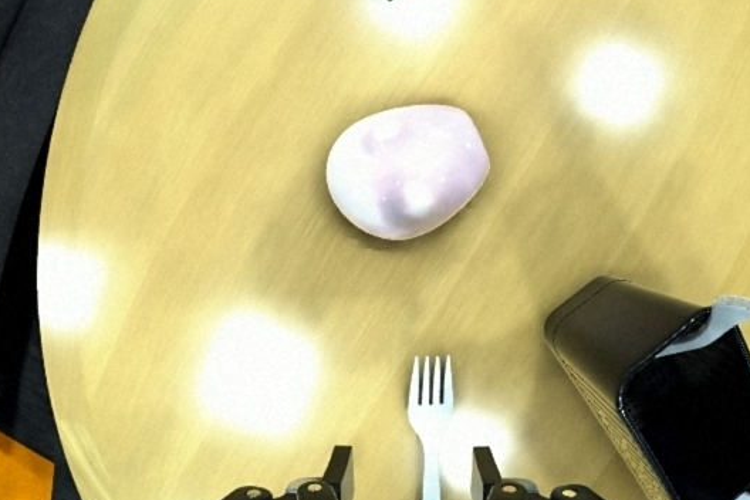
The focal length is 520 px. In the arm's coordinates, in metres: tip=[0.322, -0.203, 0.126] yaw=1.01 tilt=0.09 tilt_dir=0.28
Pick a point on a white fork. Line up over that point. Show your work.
White fork: pixel (436, 421)
Going straight down, the gripper lands at: (402, 393)
Offset right in the image ≈ 0.018 m
Offset up in the image ≈ -0.016 m
Image right, in the arm's axes = (cos(yaw), sin(yaw)) = (cos(1.01), sin(1.01)) = (0.532, 0.847)
Image up, in the arm's axes = (-sin(yaw), cos(yaw)) = (-0.847, 0.532)
Move = offset right × image right + offset up × image up = 0.018 × (0.532, 0.847) + (-0.016) × (-0.847, 0.532) = (0.023, 0.007) m
Goal = tip + move = (0.322, -0.203) + (0.023, 0.007) = (0.345, -0.196) m
Length of the move = √(0.023² + 0.007²) = 0.024 m
Lined up before moving (within 0.02 m)? 0.024 ≥ 0.02, so no
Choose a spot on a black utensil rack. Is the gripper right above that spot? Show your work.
Black utensil rack: pixel (696, 446)
Going straight down, the gripper lands at: (402, 393)
Offset right in the image ≈ 0.152 m
Offset up in the image ≈ -0.018 m
Image right, in the arm's axes = (cos(yaw), sin(yaw)) = (cos(1.01), sin(1.01)) = (0.532, 0.847)
Image up, in the arm's axes = (-sin(yaw), cos(yaw)) = (-0.847, 0.532)
Move = offset right × image right + offset up × image up = 0.152 × (0.532, 0.847) + (-0.018) × (-0.847, 0.532) = (0.096, 0.119) m
Goal = tip + move = (0.322, -0.203) + (0.096, 0.119) = (0.418, -0.084) m
Length of the move = √(0.096² + 0.119²) = 0.153 m
Lined up (within 0.02 m)? 0.153 ≥ 0.02, so no
